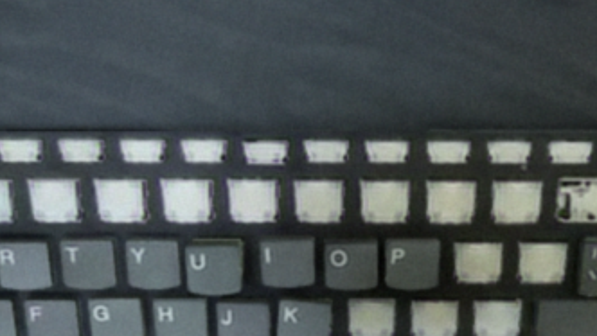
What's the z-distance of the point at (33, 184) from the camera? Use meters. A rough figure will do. 0.18 m
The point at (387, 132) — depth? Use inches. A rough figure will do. 7 in
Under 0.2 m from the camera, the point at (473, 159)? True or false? true
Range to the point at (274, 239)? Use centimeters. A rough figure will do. 18 cm
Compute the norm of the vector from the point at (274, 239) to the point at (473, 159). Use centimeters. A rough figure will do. 6 cm
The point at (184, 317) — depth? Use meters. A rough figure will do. 0.19 m
